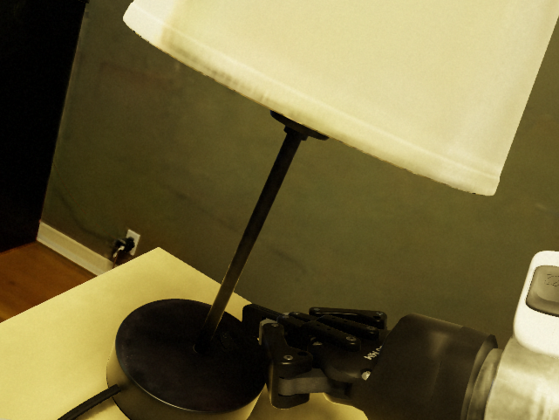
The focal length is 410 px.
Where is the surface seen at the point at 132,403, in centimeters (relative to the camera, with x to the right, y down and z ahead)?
(-10.0, 13.1, 27.5)

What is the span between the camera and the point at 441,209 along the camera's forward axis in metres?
1.541

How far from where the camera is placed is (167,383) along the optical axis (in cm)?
28.0

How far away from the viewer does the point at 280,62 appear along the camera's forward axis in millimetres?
139

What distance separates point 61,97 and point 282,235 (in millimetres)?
1134

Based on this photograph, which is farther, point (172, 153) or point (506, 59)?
point (172, 153)

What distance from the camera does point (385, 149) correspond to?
14.4 centimetres

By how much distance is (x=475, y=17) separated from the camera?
14.2 centimetres

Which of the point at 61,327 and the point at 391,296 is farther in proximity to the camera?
the point at 391,296

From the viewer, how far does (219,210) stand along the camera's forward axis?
1.826m

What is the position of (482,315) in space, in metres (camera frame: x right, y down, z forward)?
(0.803, 0.417, 1.591)

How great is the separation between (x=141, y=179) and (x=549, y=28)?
6.234ft

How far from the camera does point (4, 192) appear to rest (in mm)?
1767

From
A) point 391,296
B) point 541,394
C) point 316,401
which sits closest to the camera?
point 541,394

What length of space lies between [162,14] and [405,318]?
0.193 metres

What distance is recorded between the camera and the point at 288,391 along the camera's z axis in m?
0.218

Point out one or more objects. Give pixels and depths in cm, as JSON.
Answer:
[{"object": "lamp cord", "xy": [79, 409], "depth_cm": 26.1}, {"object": "table lamp", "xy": [324, 65], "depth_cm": 13.8}]

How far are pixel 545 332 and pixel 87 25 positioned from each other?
2084 millimetres
